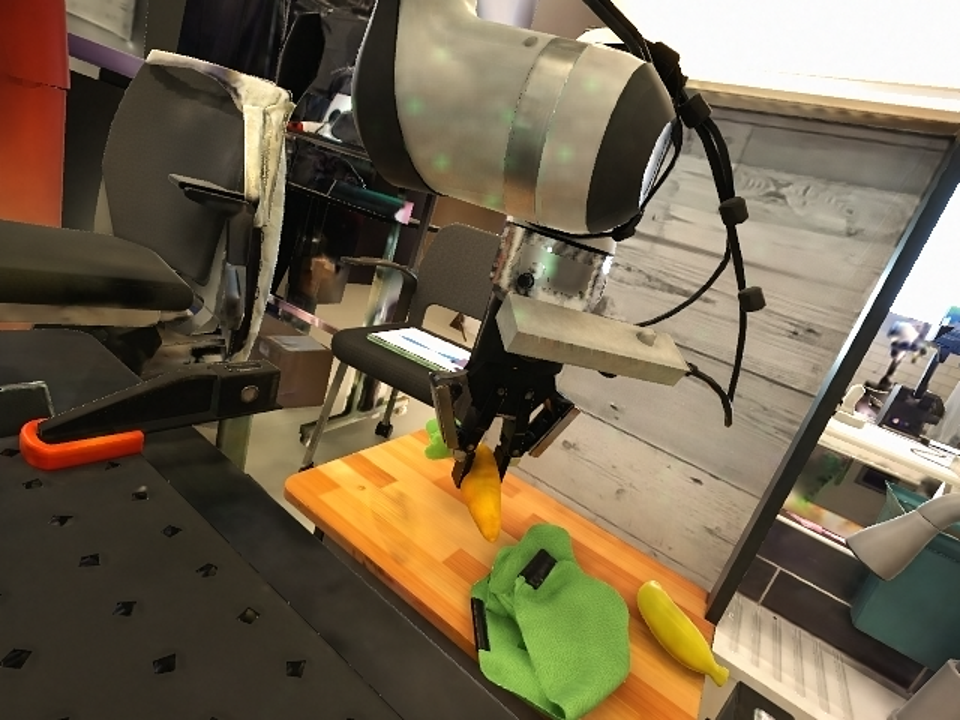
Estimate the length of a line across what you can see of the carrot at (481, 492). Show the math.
Real span: about 3.3 cm
Edges: (462, 492), (500, 492)
Apparent span = 500 - 462 = 38 px
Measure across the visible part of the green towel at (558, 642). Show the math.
Real span: about 13.1 cm
Edges: (493, 563), (604, 699)
Apparent span = sqrt((604 - 493)^2 + (699 - 563)^2) = 176 px
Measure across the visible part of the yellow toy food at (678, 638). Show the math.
Real span: about 3.1 cm
Edges: (666, 649), (694, 625)
Apparent span = sqrt((694 - 666)^2 + (649 - 625)^2) = 37 px
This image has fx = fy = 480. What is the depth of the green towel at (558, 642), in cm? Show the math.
Depth = focal length * real span / apparent span = 480 * 13.1 / 176 = 35.7 cm
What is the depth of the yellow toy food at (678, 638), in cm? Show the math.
Depth = focal length * real span / apparent span = 480 * 3.1 / 37 = 40.2 cm
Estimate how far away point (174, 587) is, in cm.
16.0
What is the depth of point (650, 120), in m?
0.23
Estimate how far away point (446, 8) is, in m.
0.25
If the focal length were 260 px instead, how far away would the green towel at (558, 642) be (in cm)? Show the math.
Depth = focal length * real span / apparent span = 260 * 13.1 / 176 = 19.4 cm
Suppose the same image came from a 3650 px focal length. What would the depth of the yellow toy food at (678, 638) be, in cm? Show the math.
Depth = focal length * real span / apparent span = 3650 * 3.1 / 37 = 305.8 cm
